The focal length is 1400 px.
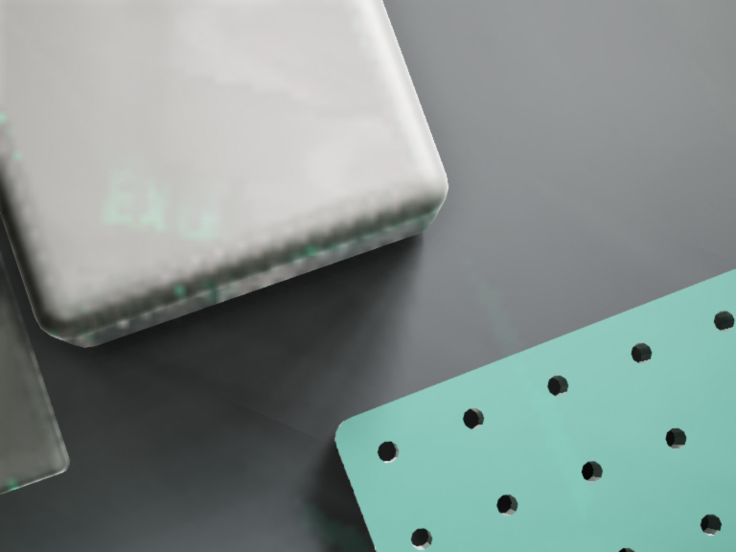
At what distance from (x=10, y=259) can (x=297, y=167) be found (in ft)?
0.323

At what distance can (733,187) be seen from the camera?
0.411 m

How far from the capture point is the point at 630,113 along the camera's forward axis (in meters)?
0.412

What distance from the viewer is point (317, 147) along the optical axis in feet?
1.167

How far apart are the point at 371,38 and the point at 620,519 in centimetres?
14.8

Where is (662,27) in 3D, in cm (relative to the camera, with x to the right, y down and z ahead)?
(8.8, -7.4, 41.5)

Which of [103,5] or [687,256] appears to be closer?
[103,5]

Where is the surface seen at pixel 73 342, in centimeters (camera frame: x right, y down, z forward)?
(-7.8, 1.8, 37.0)

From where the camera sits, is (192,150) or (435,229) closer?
(192,150)

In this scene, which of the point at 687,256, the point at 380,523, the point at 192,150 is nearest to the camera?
the point at 192,150

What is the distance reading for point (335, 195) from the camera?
35.4 cm

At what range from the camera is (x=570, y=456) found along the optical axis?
38.7 centimetres

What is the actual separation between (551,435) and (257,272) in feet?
0.314

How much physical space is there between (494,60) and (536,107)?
0.019 meters

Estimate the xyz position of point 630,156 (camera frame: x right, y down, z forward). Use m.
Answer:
(0.077, -0.035, 0.411)

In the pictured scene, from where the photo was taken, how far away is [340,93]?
358 millimetres

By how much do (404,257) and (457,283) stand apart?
17 mm

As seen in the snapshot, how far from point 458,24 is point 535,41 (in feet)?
0.076

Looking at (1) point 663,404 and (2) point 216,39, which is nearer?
(2) point 216,39

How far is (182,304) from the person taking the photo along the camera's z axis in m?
0.367

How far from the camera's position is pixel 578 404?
389mm

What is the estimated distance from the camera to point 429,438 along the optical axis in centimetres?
38.6

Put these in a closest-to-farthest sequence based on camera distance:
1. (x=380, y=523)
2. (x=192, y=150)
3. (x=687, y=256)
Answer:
(x=192, y=150) < (x=380, y=523) < (x=687, y=256)
